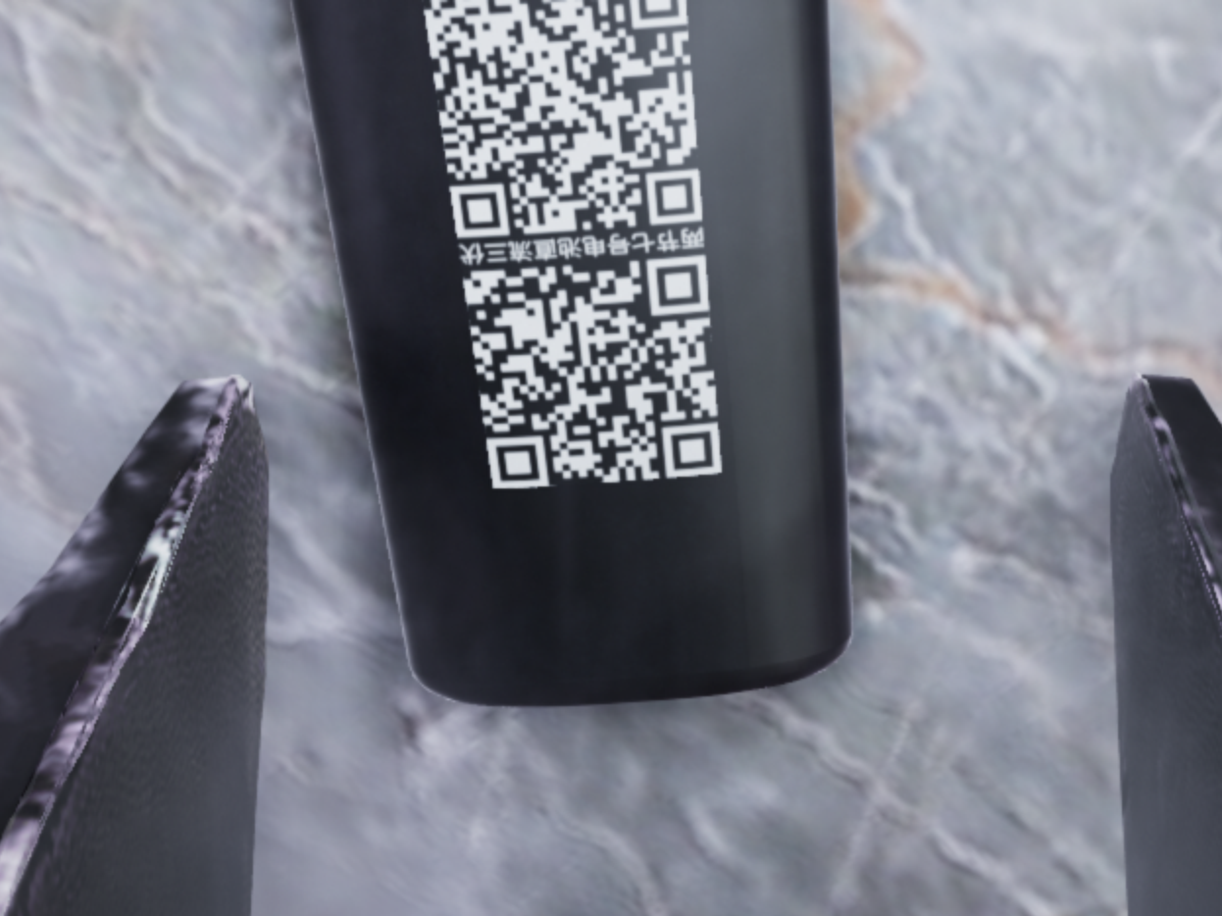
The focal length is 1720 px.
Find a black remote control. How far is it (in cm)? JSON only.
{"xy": [661, 344], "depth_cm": 13.6}
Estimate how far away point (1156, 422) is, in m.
0.127
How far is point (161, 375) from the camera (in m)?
0.154
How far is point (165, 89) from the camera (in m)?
0.142
